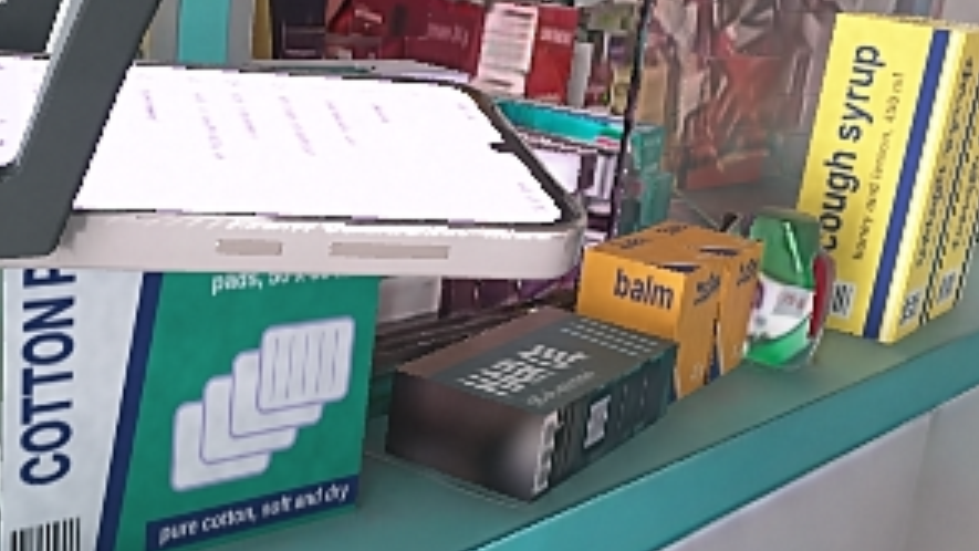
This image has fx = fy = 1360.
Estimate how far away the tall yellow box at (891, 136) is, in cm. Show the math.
Physical span ≈ 17.2 cm
Edges: (848, 331), (918, 20)
Span in pixels = √((918 − 848)² + (331 − 20)²) = 319 px
Depth = focal length × physical span / span in pixels = 1360 × 17.2 / 319 = 73.3 cm
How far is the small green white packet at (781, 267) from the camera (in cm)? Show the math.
Physical span ≈ 8.3 cm
Edges: (772, 205), (797, 368)
Span in pixels = √((797 − 772)² + (368 − 205)²) = 165 px
Depth = focal length × physical span / span in pixels = 1360 × 8.3 / 165 = 68.4 cm
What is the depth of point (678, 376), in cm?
62.2
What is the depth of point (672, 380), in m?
0.600
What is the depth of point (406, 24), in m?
0.754
